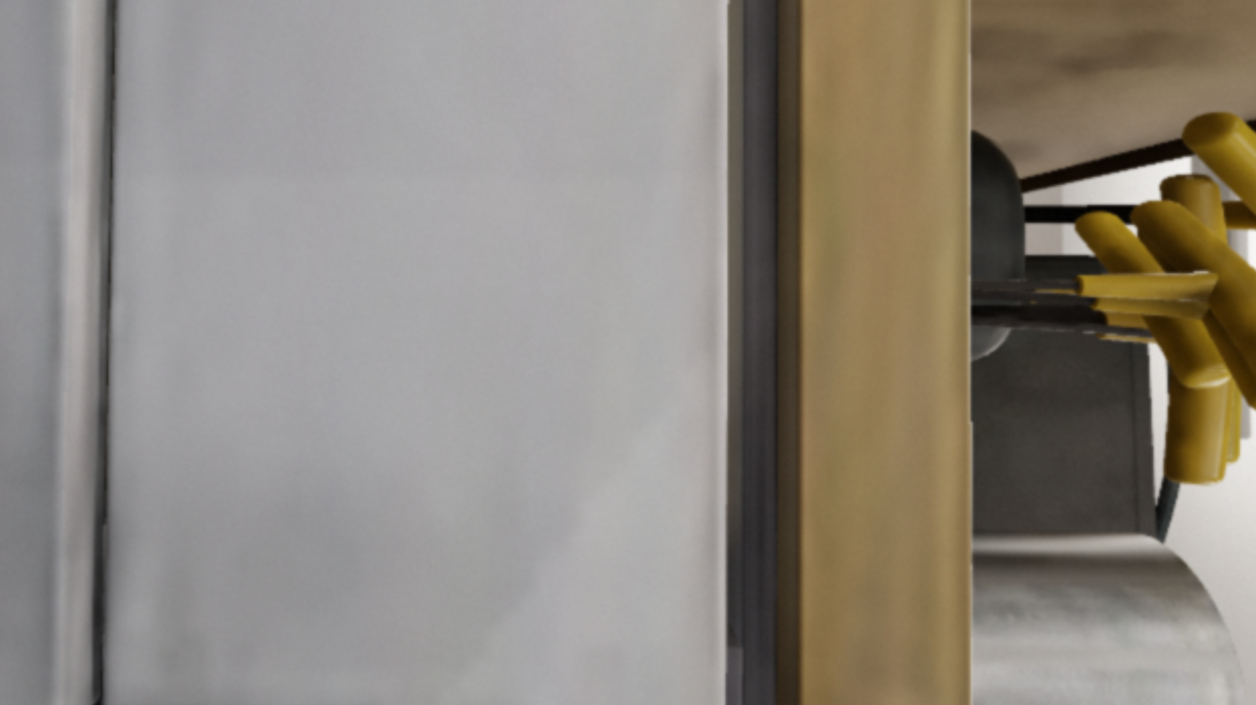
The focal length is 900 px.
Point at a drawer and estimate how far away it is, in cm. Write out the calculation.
Position in the image: (535, 396)
Opposite edges: (110, 259), (727, 263)
Size in the image = √((727 - 110)² + (263 - 259)²) = 617 px
Physical size ≈ 13.9 cm
Distance from the camera = focal length · physical size / size in the image = 900 · 13.9 / 617 = 20.3 cm
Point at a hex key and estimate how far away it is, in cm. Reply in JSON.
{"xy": [1230, 302], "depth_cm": 24.6}
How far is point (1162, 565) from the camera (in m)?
0.341
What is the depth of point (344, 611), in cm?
20.1
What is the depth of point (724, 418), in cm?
19.8
